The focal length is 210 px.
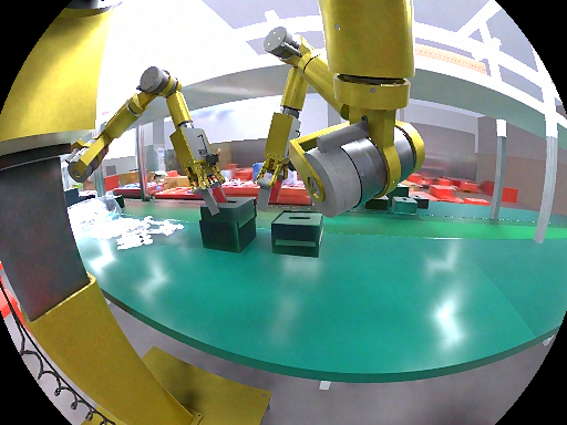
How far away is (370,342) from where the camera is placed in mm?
212

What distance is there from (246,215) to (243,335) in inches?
11.90

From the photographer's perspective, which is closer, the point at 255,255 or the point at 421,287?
the point at 421,287

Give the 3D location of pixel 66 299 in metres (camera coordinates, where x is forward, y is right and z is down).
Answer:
(0.144, -0.283, 0.114)

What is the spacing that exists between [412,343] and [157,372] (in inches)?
30.76

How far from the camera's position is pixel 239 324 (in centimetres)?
25.6

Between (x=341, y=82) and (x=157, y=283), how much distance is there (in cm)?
42.8

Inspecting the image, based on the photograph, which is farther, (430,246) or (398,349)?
(430,246)

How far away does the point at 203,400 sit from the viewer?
0.415m

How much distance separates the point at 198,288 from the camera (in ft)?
1.095

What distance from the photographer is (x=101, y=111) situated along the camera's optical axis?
707mm

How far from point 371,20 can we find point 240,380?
1.151 metres

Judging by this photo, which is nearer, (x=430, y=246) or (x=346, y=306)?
(x=346, y=306)

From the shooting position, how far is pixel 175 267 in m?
0.398

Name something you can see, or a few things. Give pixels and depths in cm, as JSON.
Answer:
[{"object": "red tray", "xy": [171, 194], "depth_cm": 113.8}, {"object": "dark box", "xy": [224, 240], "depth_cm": 46.9}, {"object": "metal post", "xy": [145, 186], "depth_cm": 113.0}]

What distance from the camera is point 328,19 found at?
0.351 feet

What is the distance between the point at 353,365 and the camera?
182mm

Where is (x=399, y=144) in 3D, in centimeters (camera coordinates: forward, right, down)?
(19.0, 12.4, -7.3)
